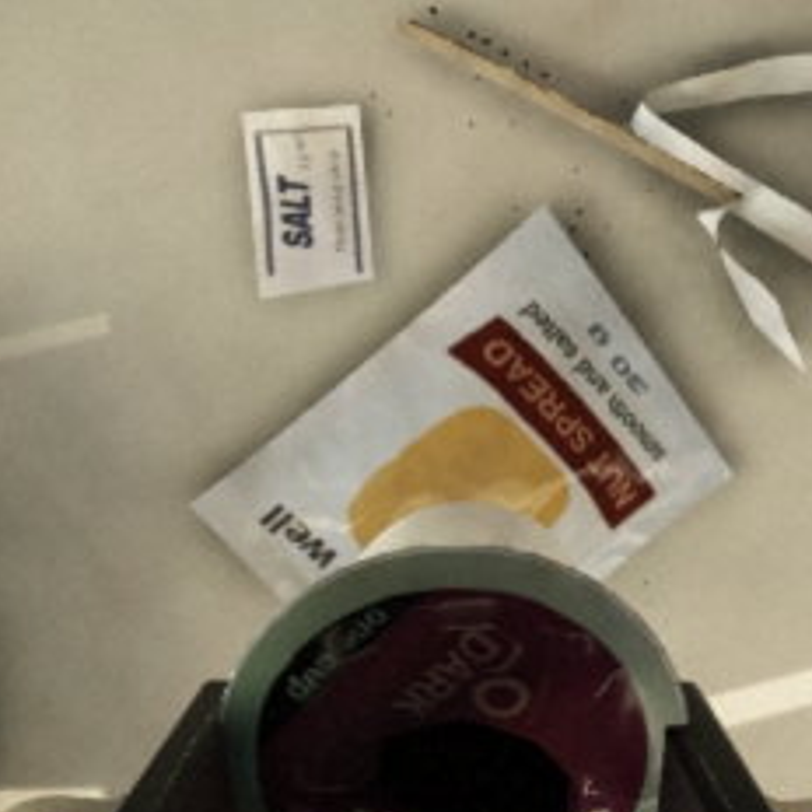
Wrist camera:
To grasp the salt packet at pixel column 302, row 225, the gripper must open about 2.5cm.
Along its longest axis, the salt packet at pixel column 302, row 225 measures 3.9cm.
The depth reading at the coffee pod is 8.8cm.
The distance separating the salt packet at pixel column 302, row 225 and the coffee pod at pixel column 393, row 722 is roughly 12.1cm.
